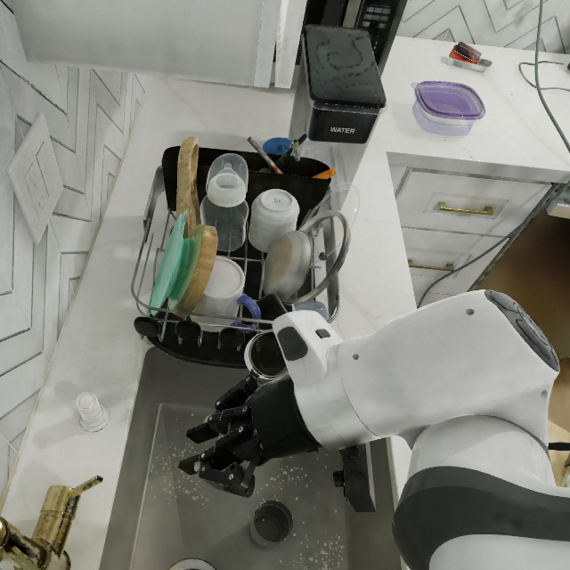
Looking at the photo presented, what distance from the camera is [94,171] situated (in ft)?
2.785

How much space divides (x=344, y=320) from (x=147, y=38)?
1.769 ft

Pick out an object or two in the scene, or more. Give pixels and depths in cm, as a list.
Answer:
- brass tap spout [6, 540]: 33.8 cm
- small clear cylinder [90, 416]: 60.2 cm
- upturned mug [268, 226]: 79.2 cm
- dish rack [229, 348]: 75.5 cm
- dark grey cup [267, 519]: 80.1 cm

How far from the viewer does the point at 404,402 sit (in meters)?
0.344

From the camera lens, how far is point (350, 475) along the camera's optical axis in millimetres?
411

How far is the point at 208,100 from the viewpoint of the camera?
4.151ft

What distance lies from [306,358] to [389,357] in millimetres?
71

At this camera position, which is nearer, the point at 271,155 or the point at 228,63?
the point at 228,63

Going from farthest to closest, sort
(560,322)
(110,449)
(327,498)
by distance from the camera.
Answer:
(560,322), (327,498), (110,449)

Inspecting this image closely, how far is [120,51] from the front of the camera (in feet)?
1.790

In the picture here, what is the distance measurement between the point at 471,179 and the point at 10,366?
1207mm

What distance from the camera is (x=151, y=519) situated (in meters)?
0.765

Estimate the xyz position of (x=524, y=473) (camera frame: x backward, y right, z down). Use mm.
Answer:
(-293, 146, 118)

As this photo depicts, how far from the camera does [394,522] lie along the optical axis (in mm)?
303

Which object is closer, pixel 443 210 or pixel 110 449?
pixel 110 449

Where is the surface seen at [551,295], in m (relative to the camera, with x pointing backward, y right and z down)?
(-1.694, 0.889, 0.049)

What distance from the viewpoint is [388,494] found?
68.7 cm

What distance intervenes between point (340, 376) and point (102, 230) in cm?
69.7
